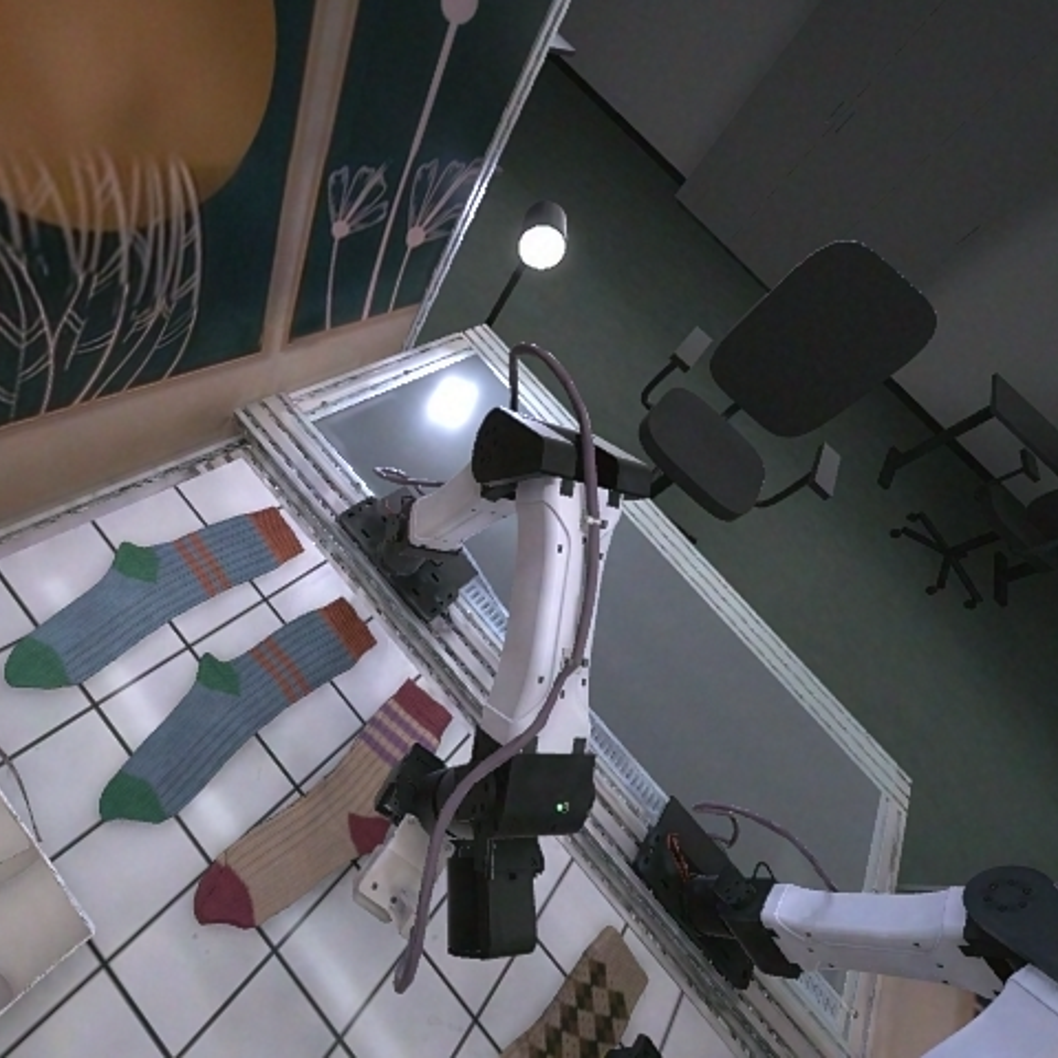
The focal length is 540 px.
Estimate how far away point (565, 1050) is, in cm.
56.5
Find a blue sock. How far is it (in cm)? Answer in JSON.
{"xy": [203, 746], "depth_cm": 56.4}
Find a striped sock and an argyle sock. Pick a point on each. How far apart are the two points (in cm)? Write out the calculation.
Striped sock: at (311, 856), depth ~ 55.3 cm
Argyle sock: at (605, 1006), depth ~ 60.2 cm
Offset in the image plane ~ 37.3 cm
Depth offset = 60.2 - 55.3 = 4.9 cm
Straight-line distance = sqrt(offset in the image plane**2 + depth offset**2) = sqrt(37.3**2 + 4.9**2) = 37.6 cm
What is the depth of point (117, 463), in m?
0.705
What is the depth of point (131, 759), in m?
0.534
